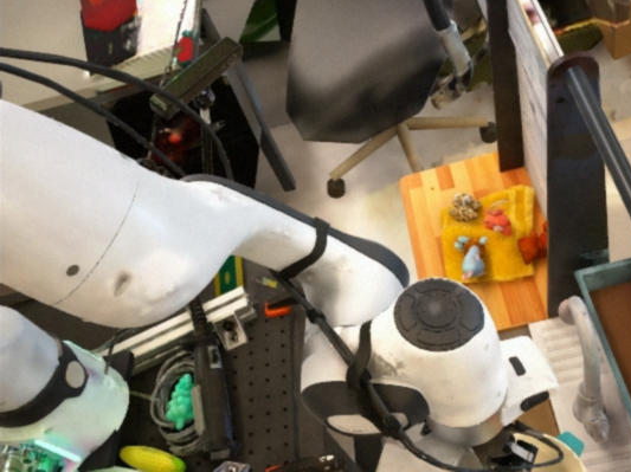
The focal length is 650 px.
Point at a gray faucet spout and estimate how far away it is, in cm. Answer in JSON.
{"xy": [568, 308], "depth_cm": 87.8}
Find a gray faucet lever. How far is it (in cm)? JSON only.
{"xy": [590, 414], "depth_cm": 90.6}
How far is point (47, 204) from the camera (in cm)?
37.2
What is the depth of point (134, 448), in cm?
90.1
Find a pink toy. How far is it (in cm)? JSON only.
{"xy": [491, 224], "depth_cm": 114.3}
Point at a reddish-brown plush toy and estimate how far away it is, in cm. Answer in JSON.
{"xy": [533, 247], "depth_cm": 111.9}
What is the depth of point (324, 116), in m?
1.609
